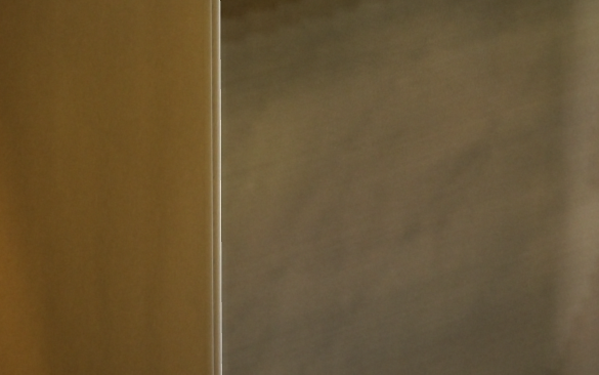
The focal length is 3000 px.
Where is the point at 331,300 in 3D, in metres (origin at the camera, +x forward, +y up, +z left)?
(1.051, -0.040, -0.011)

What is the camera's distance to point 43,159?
751mm

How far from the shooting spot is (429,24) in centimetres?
102.0

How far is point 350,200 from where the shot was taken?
1035 millimetres

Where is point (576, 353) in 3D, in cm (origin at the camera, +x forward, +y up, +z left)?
(113.8, -6.3, -10.5)

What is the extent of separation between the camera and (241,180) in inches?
39.48

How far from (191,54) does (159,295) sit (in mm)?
68

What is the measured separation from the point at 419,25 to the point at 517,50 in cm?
4.8

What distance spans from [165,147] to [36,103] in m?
0.045

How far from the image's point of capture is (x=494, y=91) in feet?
3.451

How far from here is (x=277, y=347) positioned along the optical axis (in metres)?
1.047

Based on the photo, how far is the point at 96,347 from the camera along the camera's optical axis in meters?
0.786

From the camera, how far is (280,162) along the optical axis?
3.311 ft

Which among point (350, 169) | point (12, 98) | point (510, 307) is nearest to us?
point (12, 98)

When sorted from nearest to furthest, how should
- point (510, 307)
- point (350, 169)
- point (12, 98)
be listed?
point (12, 98) → point (350, 169) → point (510, 307)

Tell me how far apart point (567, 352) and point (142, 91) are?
40.9 cm

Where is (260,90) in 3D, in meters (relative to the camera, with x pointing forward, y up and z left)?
(0.990, 0.032, 0.013)

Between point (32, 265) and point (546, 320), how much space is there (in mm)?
392

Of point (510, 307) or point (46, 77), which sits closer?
point (46, 77)

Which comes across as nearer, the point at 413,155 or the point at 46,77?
the point at 46,77

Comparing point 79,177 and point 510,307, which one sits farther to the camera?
point 510,307

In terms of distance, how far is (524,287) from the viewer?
110.5 cm

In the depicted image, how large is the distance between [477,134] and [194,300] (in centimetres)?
27.4
